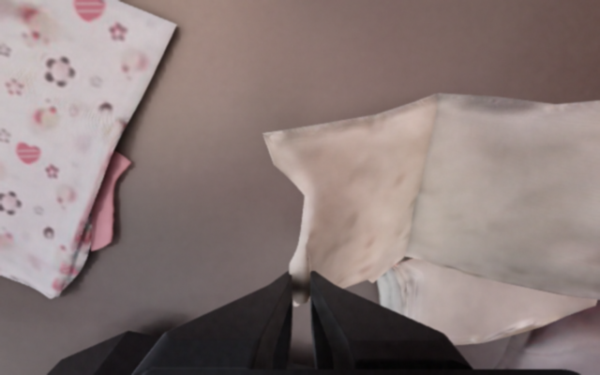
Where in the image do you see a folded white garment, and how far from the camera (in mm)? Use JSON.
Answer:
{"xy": [472, 215], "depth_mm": 166}

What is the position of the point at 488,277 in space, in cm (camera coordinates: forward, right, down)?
(18.3, 17.1, 8.1)

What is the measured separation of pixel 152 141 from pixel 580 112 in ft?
1.063

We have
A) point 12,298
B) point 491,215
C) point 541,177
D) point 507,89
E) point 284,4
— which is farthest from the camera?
point 12,298

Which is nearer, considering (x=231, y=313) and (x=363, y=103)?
(x=231, y=313)

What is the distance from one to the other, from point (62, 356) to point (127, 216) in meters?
0.235

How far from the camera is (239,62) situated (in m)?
0.192

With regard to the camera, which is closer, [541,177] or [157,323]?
[541,177]

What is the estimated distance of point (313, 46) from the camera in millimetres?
193

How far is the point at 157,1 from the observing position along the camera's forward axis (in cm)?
17.5

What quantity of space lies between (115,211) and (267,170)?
17.2 centimetres

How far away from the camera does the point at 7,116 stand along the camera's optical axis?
0.183 meters

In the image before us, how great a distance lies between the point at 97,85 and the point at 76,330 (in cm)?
30.4

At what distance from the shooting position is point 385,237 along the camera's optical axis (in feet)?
0.592

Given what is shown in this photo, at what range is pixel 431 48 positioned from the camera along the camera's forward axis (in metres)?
0.201

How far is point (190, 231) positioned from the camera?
0.769 ft

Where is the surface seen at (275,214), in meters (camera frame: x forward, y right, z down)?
(0.236, -0.029, 0.031)

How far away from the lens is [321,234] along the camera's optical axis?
111mm
